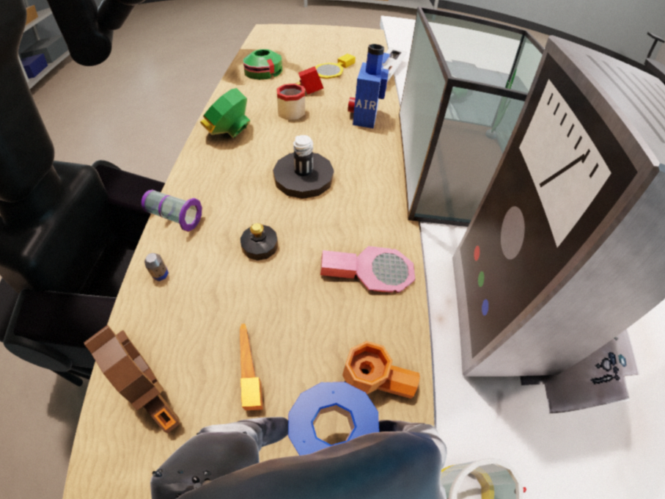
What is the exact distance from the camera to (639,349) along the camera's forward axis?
284 mm

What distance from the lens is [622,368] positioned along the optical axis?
0.273m

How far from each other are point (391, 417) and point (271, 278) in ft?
0.507

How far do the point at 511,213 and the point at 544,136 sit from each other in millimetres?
58

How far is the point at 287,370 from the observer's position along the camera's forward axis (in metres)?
0.270

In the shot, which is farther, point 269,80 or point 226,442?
point 269,80

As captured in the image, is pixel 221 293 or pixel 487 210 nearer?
pixel 487 210

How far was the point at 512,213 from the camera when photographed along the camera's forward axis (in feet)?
0.711

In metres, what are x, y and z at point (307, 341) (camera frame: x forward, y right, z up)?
(0.286, -0.020, -0.073)

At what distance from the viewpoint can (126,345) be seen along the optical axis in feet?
0.830

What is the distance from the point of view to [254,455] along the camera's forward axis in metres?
0.115

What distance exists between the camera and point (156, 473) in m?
0.082

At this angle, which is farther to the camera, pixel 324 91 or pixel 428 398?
pixel 324 91

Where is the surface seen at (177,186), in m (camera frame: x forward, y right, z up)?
(0.379, -0.172, 0.070)

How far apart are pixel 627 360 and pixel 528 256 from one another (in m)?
0.233

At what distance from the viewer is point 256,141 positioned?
42.9 cm

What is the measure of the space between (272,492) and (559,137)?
0.644ft

